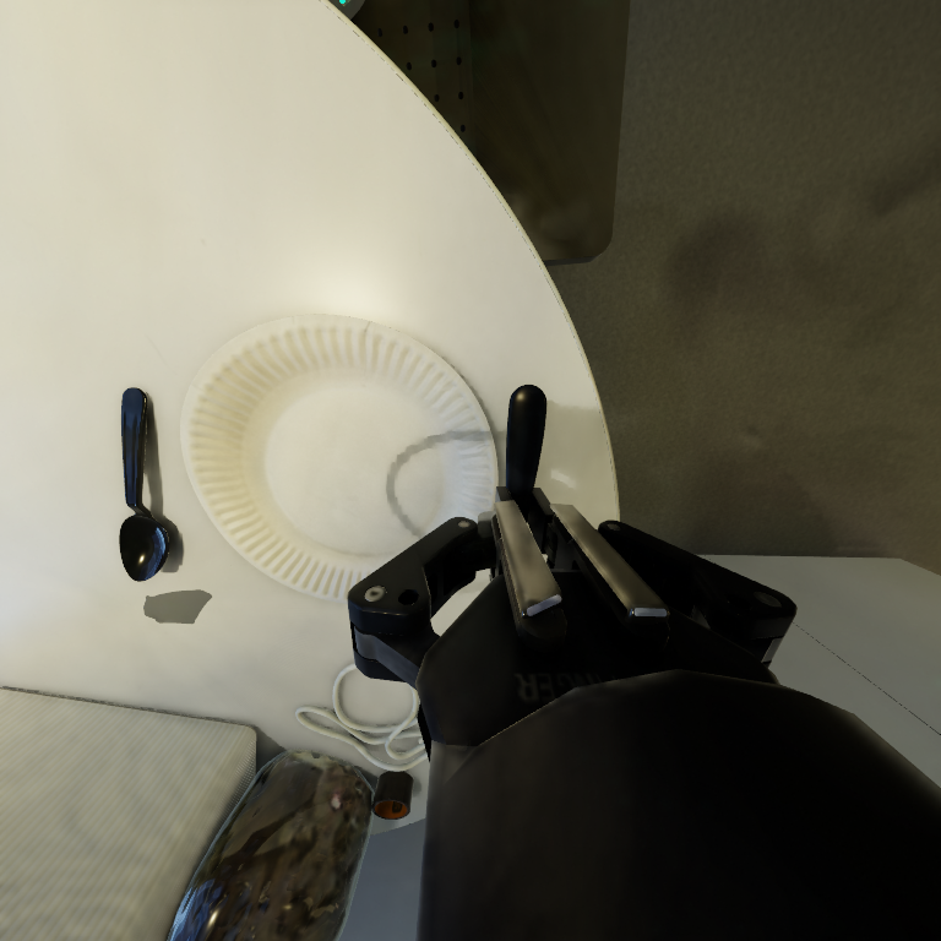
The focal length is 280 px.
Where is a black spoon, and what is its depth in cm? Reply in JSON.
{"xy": [143, 564], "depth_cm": 23.7}
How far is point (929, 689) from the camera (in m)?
0.878
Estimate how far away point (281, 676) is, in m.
0.296
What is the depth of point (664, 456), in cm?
135.7
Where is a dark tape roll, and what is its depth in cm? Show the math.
Pixel: (393, 788)
Opposite edges: (375, 792), (411, 797)
Size in the image = sqrt((411 - 375)**2 + (797 - 792)**2) = 36 px
Real size ~ 4.4 cm
Depth = focal length * real size / size in the image = 280 * 4.4 / 36 = 34.2 cm
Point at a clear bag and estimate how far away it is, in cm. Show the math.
Pixel: (256, 864)
Opposite edges: (215, 836), (356, 883)
Size in the image = sqrt((356 - 215)**2 + (883 - 836)**2) = 149 px
Real size ~ 14.3 cm
Depth = focal length * real size / size in the image = 280 * 14.3 / 149 = 26.9 cm
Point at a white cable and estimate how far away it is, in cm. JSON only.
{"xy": [338, 718], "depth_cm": 31.3}
